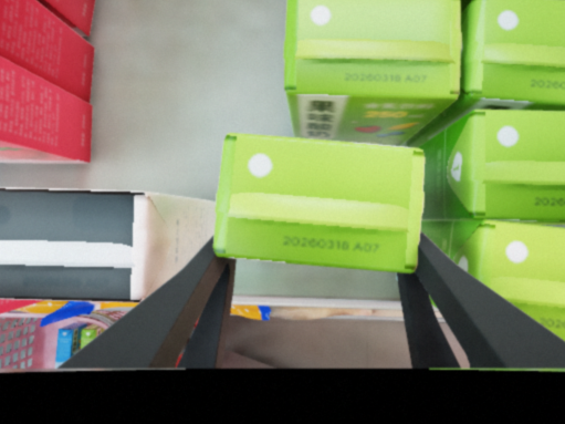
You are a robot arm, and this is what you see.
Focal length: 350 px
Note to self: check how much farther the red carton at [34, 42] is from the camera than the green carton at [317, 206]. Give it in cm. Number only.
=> 8.5
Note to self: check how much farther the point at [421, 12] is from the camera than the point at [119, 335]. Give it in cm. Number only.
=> 4.4
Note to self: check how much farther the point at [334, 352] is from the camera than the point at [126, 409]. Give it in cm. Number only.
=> 145.7
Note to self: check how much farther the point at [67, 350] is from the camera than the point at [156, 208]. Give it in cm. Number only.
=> 86.1
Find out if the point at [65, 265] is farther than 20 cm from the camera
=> Nope
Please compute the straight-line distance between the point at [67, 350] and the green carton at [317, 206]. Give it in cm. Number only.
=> 112.6
